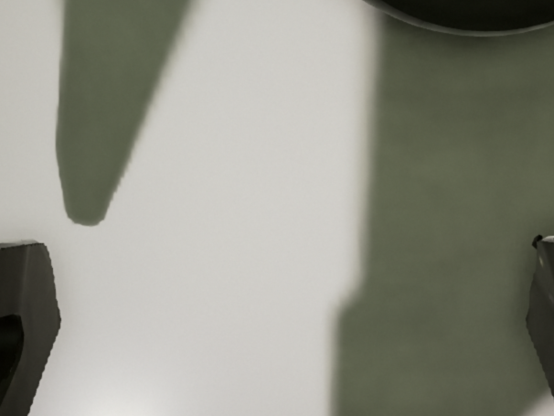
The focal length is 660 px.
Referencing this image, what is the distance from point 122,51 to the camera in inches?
3.77

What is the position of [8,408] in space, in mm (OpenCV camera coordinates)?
(-32, 24, 80)

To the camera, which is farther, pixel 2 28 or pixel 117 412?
pixel 117 412

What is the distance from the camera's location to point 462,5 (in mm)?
74

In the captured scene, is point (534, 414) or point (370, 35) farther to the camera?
point (534, 414)

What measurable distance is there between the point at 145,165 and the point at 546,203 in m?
0.063

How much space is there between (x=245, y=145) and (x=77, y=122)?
0.025 m

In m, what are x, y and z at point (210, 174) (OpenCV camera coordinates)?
(-0.010, -0.005, 0.102)

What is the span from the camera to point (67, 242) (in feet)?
0.349

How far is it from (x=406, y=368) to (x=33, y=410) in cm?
6.6

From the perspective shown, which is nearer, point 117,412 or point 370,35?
point 370,35

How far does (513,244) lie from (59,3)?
0.078 metres

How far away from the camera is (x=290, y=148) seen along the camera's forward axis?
3.97 inches

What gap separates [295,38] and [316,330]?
4.8 centimetres

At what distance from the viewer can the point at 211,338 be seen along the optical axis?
4.43 inches

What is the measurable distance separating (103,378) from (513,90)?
0.082 metres

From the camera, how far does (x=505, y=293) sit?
0.110 m

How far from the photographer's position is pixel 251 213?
10.5cm

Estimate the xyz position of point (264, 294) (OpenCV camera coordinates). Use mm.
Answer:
(-2, 14, 110)

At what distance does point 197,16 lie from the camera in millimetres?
94

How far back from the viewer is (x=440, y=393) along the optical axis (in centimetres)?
11.7
